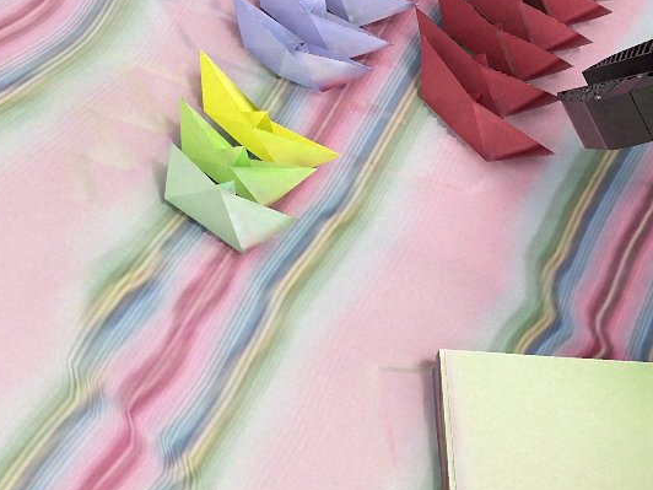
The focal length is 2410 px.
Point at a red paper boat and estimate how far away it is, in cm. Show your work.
Position in the image: (447, 93)
Edges: (455, 131), (483, 100)
Apparent size = √((483 - 455)² + (131 - 100)²) = 42 px
Real size ≈ 2.2 cm
Depth = focal length · real size / apparent size = 2410 · 2.2 / 42 = 126.2 cm
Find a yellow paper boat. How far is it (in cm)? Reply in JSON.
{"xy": [254, 136], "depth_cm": 120.7}
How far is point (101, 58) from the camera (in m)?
1.230
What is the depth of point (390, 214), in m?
1.224
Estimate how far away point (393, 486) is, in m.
1.095
